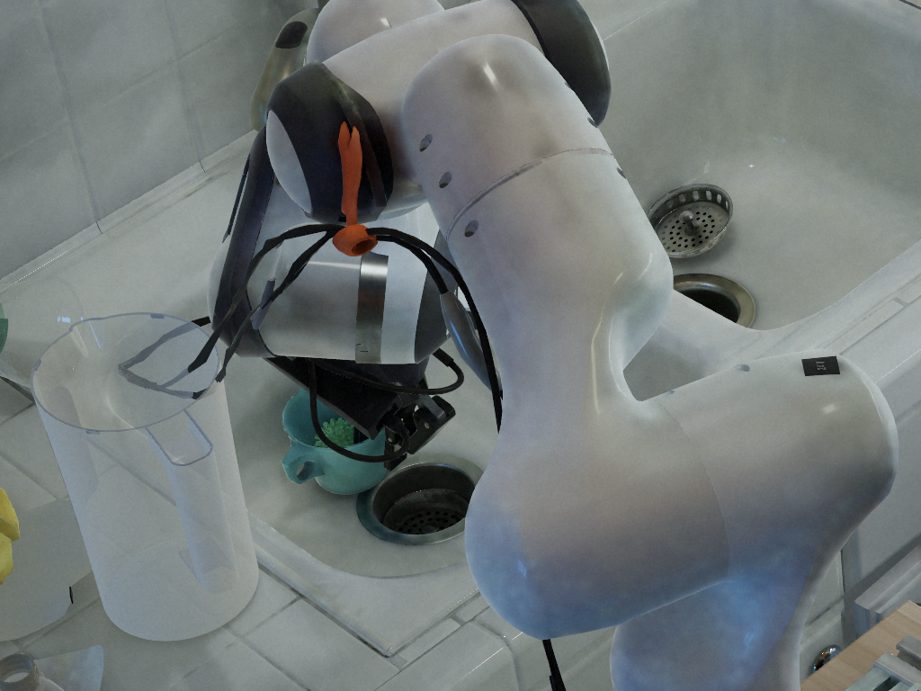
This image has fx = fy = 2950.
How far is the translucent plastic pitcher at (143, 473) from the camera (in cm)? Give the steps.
True span ~ 23.3 cm
Edges: (115, 315), (174, 640)
Span in the image = sqrt((174 - 115)**2 + (640 - 315)**2) = 330 px
Distance from the camera = focal length * true span / span in the image = 2950 * 23.3 / 330 = 208.3 cm
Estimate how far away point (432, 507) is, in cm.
254.8
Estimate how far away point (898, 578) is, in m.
2.340
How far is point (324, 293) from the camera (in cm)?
215.9
